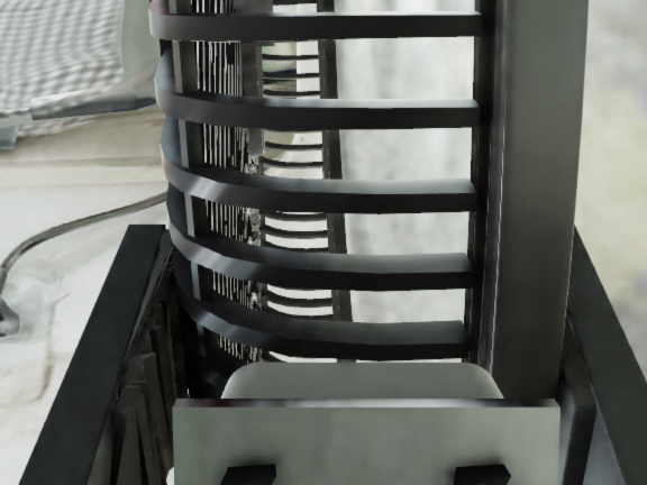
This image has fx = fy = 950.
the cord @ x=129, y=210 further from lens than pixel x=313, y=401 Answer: yep
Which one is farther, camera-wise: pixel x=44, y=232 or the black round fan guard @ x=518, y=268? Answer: pixel x=44, y=232
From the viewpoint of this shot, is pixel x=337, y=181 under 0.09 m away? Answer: nope
